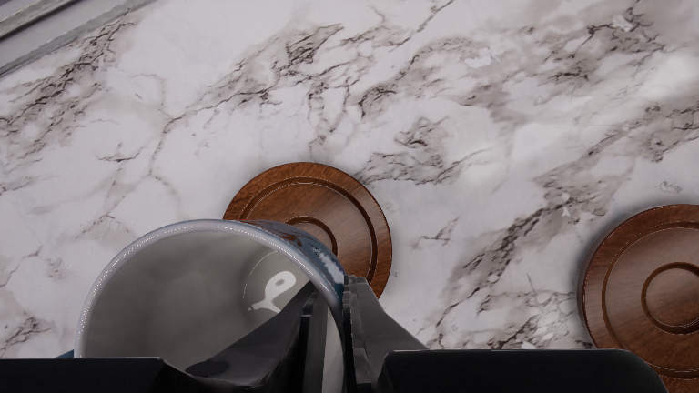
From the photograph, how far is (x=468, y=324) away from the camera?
0.889ft

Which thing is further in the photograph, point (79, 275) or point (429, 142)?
point (79, 275)

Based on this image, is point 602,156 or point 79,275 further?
point 79,275

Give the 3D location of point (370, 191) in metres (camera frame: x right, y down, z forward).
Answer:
(0.014, -0.003, 0.276)

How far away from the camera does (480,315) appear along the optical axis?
27.0cm

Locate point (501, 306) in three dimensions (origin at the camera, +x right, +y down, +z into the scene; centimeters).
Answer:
(9.5, 6.8, 26.9)

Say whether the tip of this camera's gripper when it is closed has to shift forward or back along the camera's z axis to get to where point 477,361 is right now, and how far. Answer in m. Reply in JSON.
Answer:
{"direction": "back", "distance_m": 0.108}

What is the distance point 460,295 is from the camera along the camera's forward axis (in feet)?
0.890

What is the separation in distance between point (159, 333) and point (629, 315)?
0.834 ft

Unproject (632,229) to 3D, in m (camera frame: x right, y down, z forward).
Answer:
(0.164, 0.019, 0.250)

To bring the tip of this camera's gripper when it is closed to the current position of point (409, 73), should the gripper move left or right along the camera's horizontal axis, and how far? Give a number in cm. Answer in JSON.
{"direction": "right", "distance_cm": 4.1}

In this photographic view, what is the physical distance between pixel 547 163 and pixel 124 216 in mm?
278

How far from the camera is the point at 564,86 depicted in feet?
0.869

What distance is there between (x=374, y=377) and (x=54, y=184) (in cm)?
31.2

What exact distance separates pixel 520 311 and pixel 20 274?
0.335 m

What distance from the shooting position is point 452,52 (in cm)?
27.1

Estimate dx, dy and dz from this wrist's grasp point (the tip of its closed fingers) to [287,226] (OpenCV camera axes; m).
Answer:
(-0.019, -0.015, 0.014)

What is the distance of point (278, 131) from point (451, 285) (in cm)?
14.9

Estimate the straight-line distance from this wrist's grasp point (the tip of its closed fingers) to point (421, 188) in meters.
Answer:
0.144

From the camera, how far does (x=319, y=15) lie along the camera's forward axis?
27.8 centimetres

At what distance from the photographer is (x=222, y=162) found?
285 millimetres

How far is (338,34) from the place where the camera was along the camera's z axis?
27.7 centimetres

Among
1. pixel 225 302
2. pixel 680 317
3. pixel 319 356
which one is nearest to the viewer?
pixel 319 356

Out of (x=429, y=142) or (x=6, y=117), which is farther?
(x=6, y=117)

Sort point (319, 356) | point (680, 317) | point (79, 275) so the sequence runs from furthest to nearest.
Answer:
1. point (79, 275)
2. point (680, 317)
3. point (319, 356)

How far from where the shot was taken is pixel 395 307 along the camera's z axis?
27.5cm

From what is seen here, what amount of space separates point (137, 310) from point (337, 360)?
0.073 m
